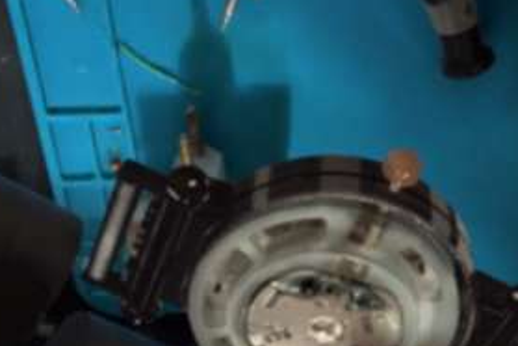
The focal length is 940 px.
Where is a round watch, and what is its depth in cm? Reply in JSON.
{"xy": [297, 328], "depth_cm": 10.8}
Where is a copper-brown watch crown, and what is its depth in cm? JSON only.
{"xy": [401, 160], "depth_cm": 9.9}
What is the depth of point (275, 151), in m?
0.346
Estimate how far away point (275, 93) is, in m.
0.333
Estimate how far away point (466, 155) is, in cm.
34.8
